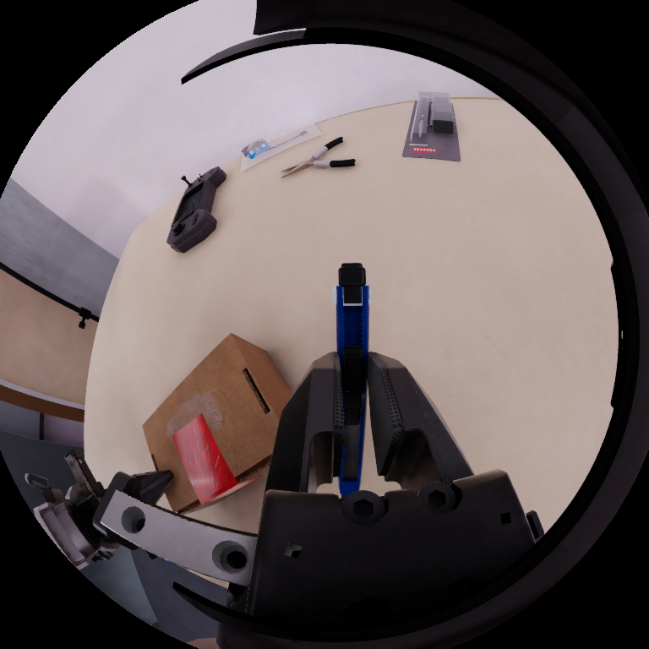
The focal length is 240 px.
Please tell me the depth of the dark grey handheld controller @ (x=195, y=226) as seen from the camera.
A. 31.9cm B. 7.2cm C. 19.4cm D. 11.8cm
A
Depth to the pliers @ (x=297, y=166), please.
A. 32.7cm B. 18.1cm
A
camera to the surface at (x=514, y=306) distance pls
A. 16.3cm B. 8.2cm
A
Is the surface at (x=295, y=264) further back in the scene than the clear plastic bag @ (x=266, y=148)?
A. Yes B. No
B
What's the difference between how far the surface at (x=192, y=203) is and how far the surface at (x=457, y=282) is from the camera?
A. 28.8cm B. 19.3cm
B
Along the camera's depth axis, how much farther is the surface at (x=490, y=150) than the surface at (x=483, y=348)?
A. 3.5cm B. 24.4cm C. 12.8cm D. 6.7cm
D
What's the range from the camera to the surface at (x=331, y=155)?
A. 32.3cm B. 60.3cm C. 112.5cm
A
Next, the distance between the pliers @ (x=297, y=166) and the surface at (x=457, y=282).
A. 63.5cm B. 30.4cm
B
